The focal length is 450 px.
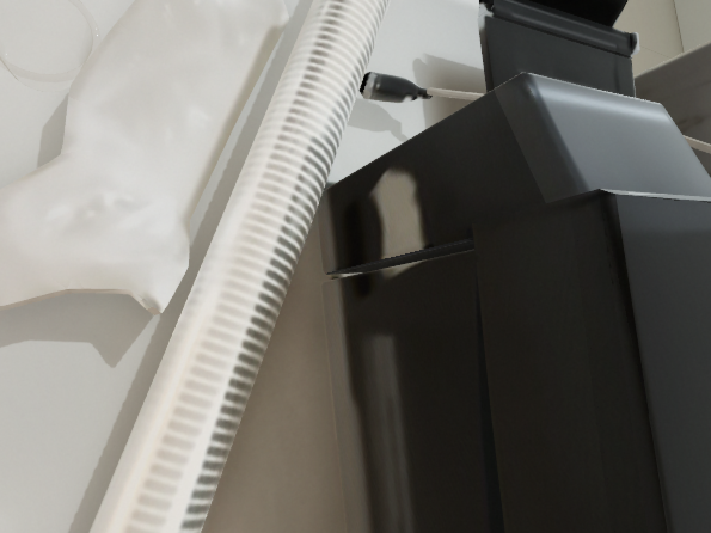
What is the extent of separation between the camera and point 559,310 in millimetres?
135

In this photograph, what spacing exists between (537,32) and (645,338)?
295 mm

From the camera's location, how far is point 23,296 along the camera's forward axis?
17.3 cm

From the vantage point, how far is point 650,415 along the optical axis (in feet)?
0.383

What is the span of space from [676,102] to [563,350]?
549mm

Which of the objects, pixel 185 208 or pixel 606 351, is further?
pixel 185 208

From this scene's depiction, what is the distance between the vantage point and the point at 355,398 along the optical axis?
0.241 m

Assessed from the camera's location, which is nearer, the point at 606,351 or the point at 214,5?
the point at 606,351

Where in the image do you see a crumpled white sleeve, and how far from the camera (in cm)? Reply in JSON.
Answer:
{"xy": [66, 212], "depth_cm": 18.2}

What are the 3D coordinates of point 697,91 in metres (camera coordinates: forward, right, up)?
(0.513, 0.384, 0.197)

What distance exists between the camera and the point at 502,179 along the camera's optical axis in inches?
6.06

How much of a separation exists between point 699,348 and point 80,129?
24.5 cm

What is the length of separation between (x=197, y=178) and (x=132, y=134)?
3.6cm

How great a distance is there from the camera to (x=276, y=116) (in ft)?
0.747

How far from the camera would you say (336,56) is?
24.0cm

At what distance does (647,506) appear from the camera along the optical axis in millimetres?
115

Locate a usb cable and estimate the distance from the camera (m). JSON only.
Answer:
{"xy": [405, 90], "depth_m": 0.290}

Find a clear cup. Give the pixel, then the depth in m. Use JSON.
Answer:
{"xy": [41, 46], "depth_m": 0.206}

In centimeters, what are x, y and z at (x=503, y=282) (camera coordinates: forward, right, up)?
(15.3, 5.0, -0.5)

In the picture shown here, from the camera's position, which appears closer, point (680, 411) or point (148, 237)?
point (680, 411)
